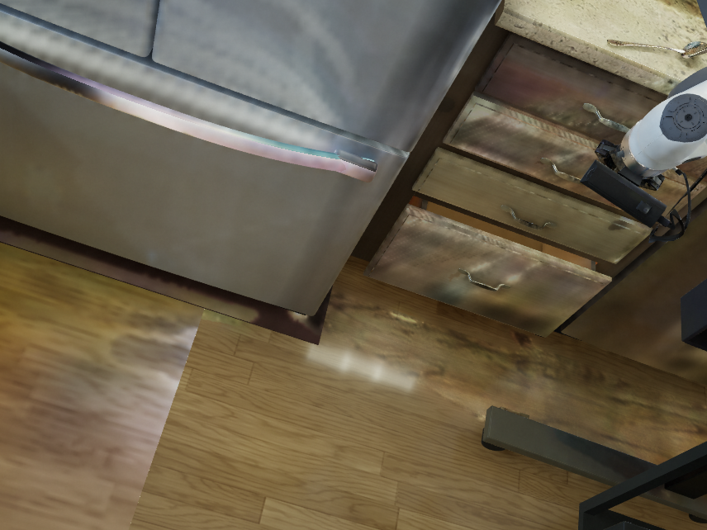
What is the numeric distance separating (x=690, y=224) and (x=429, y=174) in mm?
529

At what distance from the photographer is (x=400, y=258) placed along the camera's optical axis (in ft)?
5.874

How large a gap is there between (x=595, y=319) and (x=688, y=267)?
0.283 m

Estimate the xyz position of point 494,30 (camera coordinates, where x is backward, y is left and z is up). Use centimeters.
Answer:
(-132.2, -23.5, 38.9)

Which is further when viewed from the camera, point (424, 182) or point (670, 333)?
point (670, 333)

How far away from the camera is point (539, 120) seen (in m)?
1.441

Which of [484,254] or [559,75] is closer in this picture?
[559,75]

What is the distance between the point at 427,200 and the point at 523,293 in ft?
1.075

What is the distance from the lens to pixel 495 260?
1732mm

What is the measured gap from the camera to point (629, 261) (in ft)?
5.707

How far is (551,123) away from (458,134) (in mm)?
169

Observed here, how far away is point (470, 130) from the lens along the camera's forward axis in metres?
1.478

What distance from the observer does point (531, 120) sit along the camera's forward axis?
1.441 meters

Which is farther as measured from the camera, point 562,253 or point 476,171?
point 562,253

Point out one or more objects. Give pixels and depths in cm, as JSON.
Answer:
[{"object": "drawer", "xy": [526, 204], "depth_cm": 162.2}]

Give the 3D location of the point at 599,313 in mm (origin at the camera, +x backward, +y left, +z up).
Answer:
(-1879, -582, -114)

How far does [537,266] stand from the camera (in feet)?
5.650

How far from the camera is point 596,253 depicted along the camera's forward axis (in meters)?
1.707
